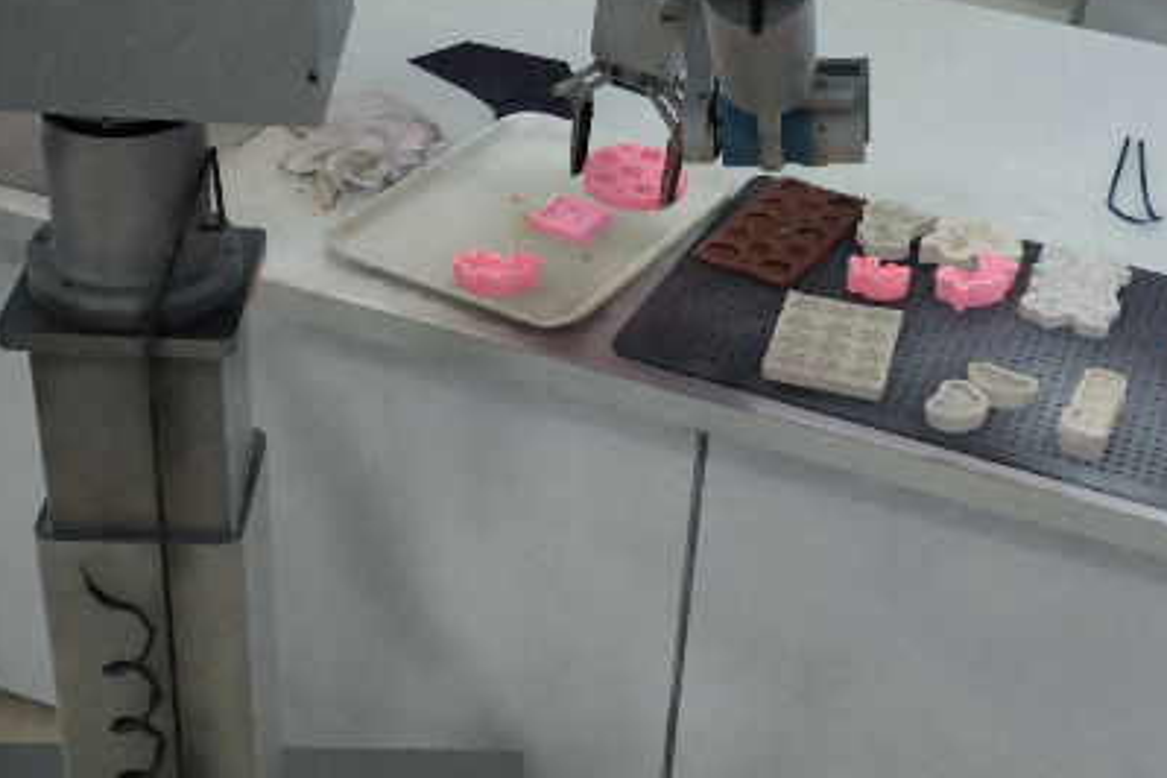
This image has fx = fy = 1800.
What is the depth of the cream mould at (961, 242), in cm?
187.1
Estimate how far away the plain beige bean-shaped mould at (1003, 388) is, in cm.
157.2
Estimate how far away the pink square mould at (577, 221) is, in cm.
180.0
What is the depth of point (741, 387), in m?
1.560
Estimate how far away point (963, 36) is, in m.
2.315
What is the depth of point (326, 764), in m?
1.818
